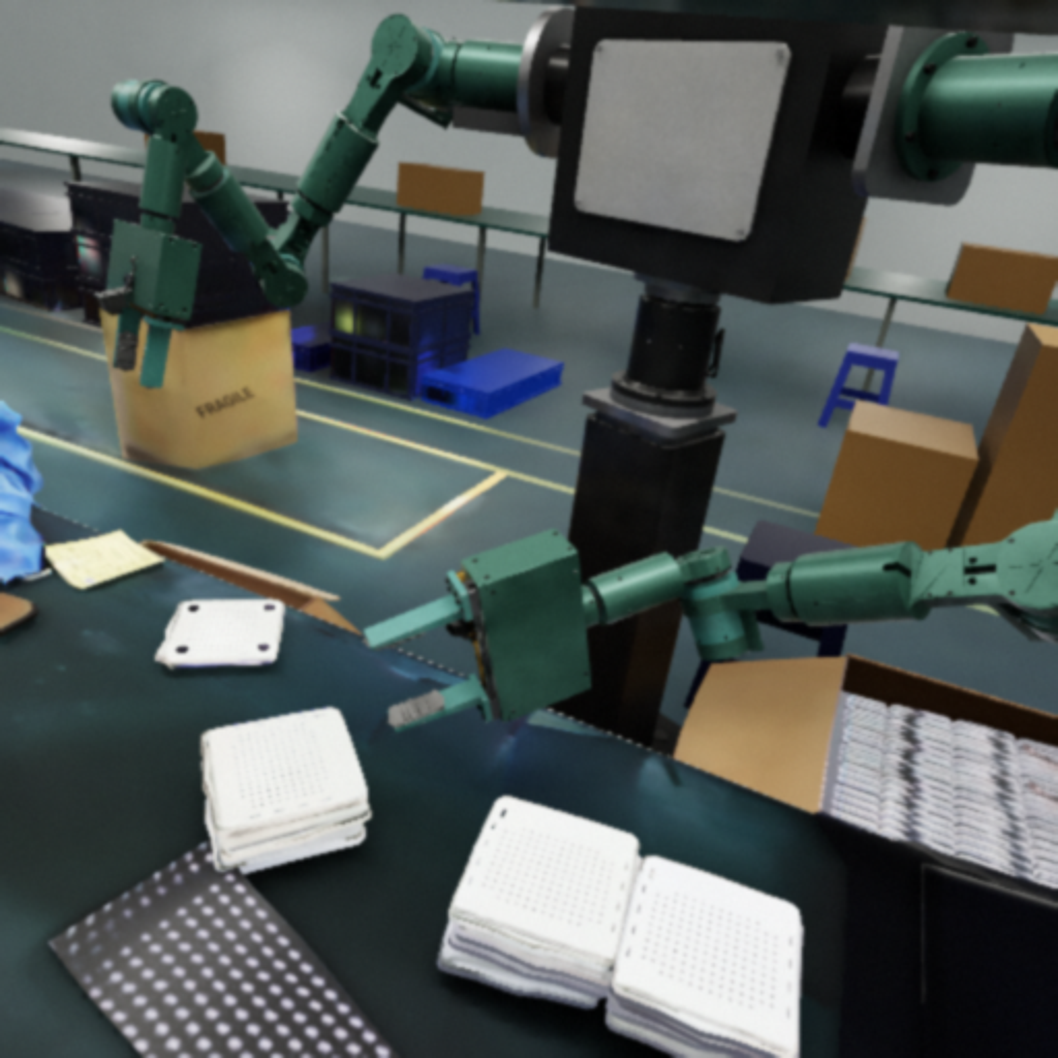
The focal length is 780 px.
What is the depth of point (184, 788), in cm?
69.7
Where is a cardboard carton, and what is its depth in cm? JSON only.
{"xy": [796, 705], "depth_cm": 118.7}
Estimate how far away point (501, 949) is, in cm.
53.1
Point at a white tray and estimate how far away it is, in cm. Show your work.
Position in the image: (490, 916)
Opposite edges: (471, 859), (625, 906)
Apparent size = sqrt((625 - 471)**2 + (906 - 859)**2) = 161 px
Real size ~ 11.5 cm
Depth = focal length * real size / apparent size = 780 * 11.5 / 161 = 55.7 cm
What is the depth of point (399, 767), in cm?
74.9
